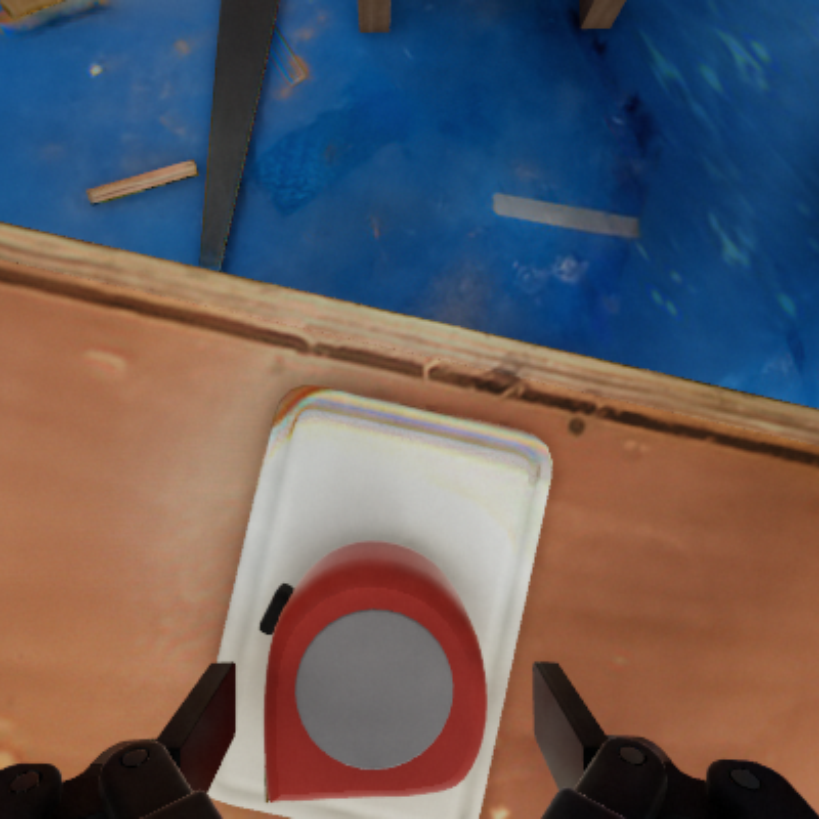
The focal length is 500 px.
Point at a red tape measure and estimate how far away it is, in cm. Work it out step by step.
Pixel: (388, 691)
Endpoints: (266, 672), (483, 667)
Size in the image = sqrt((483 - 266)^2 + (672 - 667)^2) = 217 px
True size ≈ 6.9 cm
Distance from the camera = focal length * true size / size in the image = 500 * 6.9 / 217 = 15.9 cm
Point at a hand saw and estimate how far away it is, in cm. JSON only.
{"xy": [256, 27], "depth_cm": 54.7}
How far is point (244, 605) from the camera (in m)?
0.206
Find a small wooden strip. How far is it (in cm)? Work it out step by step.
Pixel: (152, 177)
Endpoints: (88, 198), (196, 167)
Size in the image = sqrt((196 - 88)^2 + (198 - 167)^2) = 112 px
True size ≈ 12.2 cm
Distance from the camera = focal length * true size / size in the image = 500 * 12.2 / 112 = 54.5 cm
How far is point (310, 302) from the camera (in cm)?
21.5
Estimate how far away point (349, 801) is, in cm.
20.2
